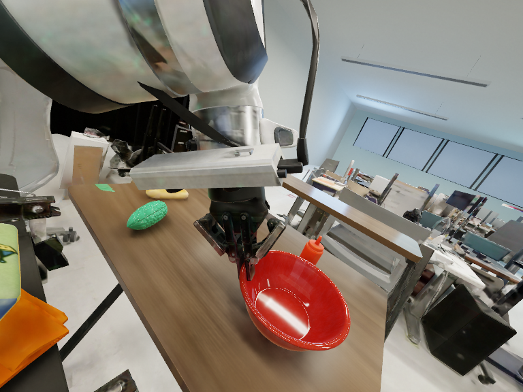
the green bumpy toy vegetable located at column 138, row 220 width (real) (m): 0.040
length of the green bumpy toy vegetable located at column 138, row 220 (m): 0.084
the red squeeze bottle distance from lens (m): 0.360
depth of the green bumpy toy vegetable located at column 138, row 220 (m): 0.347
